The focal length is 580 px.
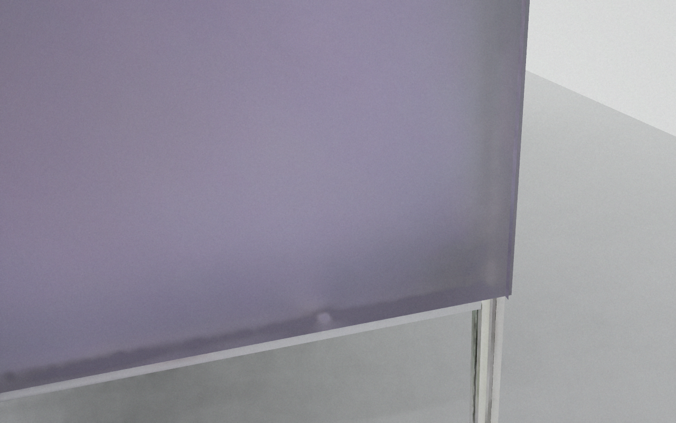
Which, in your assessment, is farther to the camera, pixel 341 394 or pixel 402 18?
pixel 341 394

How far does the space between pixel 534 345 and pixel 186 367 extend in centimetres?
98.5

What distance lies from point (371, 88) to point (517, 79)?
0.149 metres

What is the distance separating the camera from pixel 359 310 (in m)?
0.661

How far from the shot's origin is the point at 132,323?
611mm

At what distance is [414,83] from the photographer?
0.557m

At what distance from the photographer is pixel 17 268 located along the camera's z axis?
0.560 metres

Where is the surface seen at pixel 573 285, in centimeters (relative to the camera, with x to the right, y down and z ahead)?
(74.9, 23.6, 184.8)

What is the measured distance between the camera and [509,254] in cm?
66.3

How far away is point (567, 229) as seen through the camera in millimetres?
2160

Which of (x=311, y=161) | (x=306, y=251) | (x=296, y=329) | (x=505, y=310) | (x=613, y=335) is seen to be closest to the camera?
(x=311, y=161)

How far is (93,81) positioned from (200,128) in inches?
3.82

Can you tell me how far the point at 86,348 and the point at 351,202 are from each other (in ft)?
1.048

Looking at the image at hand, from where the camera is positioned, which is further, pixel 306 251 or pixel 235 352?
pixel 235 352

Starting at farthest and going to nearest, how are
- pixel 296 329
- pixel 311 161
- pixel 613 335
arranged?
1. pixel 613 335
2. pixel 296 329
3. pixel 311 161

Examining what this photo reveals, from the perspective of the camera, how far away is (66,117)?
1.670 feet

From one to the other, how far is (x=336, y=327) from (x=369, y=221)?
0.136 meters

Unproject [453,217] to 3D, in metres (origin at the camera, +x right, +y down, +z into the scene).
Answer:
(0.126, 0.006, 0.631)

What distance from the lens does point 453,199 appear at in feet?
2.040

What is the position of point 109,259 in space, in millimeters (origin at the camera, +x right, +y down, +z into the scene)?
(-226, 47, 575)

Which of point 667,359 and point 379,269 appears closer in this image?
point 379,269

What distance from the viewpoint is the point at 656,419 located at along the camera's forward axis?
1.358 metres

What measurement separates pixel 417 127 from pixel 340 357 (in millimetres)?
1177
